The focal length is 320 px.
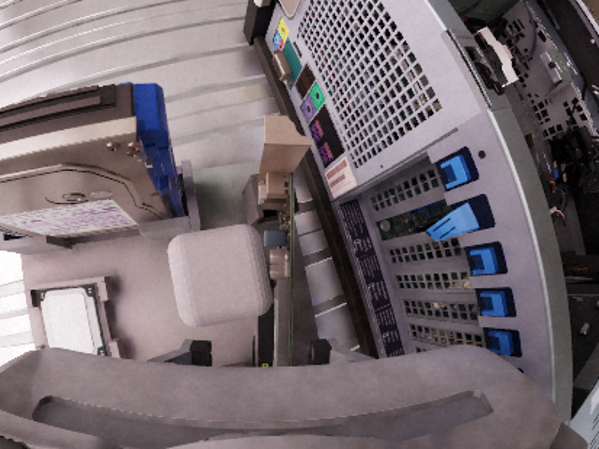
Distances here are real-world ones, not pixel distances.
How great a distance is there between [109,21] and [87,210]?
0.231m

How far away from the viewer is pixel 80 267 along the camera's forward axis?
0.193m

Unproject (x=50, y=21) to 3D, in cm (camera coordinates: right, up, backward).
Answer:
(-24.6, 20.4, -20.7)

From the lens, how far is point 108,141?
75mm

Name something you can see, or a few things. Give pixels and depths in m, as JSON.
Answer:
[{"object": "hard drive", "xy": [41, 167], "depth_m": 0.072}, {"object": "gpu", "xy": [280, 133], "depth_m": 0.123}]

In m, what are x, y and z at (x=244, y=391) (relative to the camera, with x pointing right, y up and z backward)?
(-0.017, -0.057, -0.098)

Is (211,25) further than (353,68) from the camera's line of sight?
Yes

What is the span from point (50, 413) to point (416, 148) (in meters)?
0.180

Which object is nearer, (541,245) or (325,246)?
(541,245)

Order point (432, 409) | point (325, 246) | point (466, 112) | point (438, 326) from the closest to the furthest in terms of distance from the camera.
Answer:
point (432, 409)
point (466, 112)
point (438, 326)
point (325, 246)

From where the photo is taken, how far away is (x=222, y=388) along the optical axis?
99 millimetres

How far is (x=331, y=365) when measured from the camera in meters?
0.120

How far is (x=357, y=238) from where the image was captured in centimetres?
24.1

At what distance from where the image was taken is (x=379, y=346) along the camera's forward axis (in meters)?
0.238

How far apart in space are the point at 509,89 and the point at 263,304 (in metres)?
0.458

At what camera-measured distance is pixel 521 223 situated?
10.3 cm

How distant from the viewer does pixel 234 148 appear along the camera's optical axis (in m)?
0.246

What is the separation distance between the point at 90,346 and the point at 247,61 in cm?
26.6
